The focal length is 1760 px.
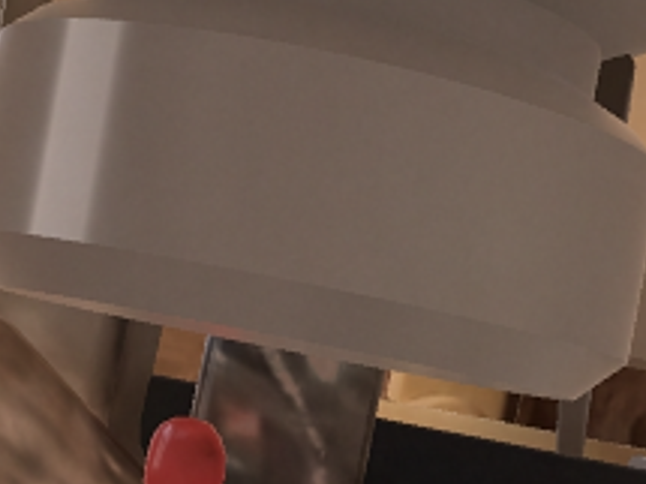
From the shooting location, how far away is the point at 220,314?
0.163 metres

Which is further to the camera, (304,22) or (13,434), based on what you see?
(13,434)

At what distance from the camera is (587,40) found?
18.5cm

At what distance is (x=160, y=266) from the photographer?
6.37 inches

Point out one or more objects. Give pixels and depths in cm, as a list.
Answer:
- sewing machine hand wheel (383,154): 16.0 cm

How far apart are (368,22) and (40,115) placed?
0.033 metres

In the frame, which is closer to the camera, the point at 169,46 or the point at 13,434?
the point at 169,46

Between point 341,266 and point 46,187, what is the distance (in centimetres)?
3.0

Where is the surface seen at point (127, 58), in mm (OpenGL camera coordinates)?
(-18, 17, -166)

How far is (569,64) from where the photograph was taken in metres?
0.182

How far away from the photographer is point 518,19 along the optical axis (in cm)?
17.5

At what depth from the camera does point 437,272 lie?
0.161 m

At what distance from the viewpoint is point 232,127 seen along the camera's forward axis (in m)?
0.161

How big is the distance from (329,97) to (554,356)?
0.035 meters

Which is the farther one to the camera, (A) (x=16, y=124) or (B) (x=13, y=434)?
(B) (x=13, y=434)

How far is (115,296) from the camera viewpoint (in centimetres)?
16.7

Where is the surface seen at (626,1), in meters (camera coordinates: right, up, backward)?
(0.031, 0.025, -0.179)
